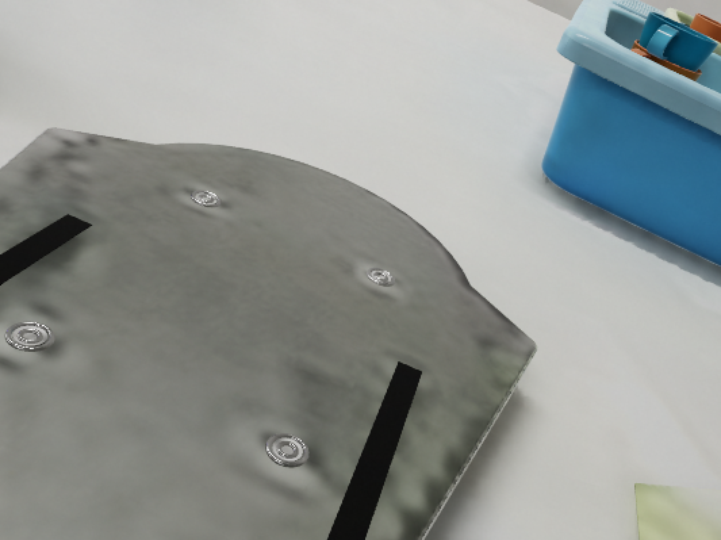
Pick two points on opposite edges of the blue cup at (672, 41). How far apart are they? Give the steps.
True span ~ 5.4 cm
Endpoints: (644, 27), (707, 59)
Span in pixels = sqrt((707 - 644)**2 + (59 - 27)**2) = 71 px
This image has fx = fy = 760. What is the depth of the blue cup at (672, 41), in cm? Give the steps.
Depth = focal length * true span / span in pixels = 760 * 5.4 / 71 = 57.8 cm
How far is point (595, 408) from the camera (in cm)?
29.6
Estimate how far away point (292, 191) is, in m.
0.303
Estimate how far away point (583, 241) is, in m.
0.438
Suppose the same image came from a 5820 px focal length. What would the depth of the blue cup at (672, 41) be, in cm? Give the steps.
Depth = focal length * true span / span in pixels = 5820 * 5.4 / 71 = 442.6 cm
